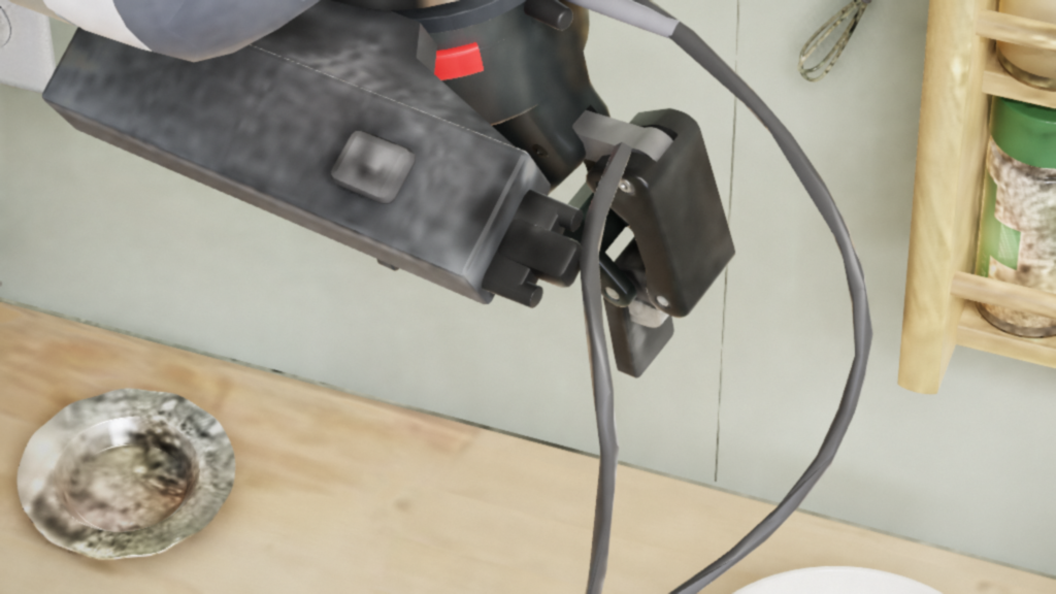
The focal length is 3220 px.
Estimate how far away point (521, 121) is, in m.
0.90
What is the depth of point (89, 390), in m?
1.54
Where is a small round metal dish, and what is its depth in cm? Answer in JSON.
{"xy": [98, 475], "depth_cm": 149.4}
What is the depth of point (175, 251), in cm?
152.0
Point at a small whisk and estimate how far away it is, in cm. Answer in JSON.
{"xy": [800, 64], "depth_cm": 127.7}
